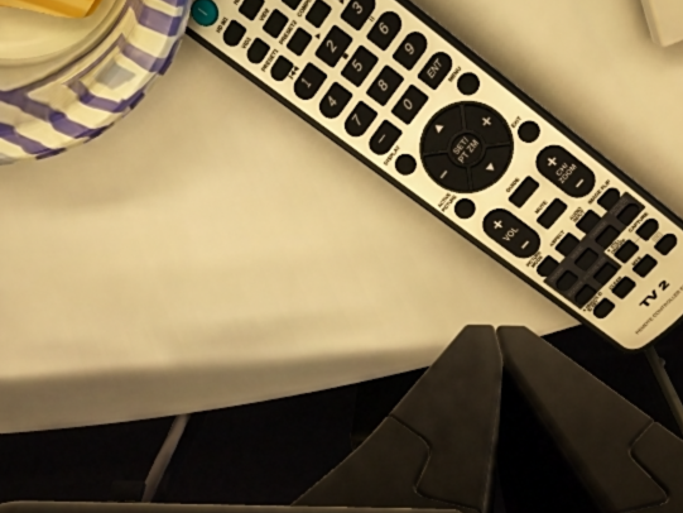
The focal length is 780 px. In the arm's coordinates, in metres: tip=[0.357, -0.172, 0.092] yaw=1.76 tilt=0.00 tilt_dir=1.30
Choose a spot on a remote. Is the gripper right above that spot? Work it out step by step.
Remote: pixel (489, 176)
Spot straight below the gripper: (457, 121)
Gap right in the picture ≈ 0.011 m
Gap up in the picture ≈ -0.018 m
Picture right, in the arm's axes = (cos(yaw), sin(yaw)) = (cos(1.76), sin(1.76)) = (-0.188, 0.982)
Picture up, in the arm's axes = (-sin(yaw), cos(yaw)) = (-0.982, -0.188)
Move = gap right * picture right + gap up * picture up = 0.011 * (-0.188, 0.982) + (-0.018) * (-0.982, -0.188) = (0.016, 0.014) m
Target = tip + move = (0.357, -0.172) + (0.016, 0.014) = (0.373, -0.158) m
Distance to move = sqrt(0.016^2 + 0.014^2) = 0.021 m
Lined up (within 0.02 m)? 0.021 >= 0.02, so no
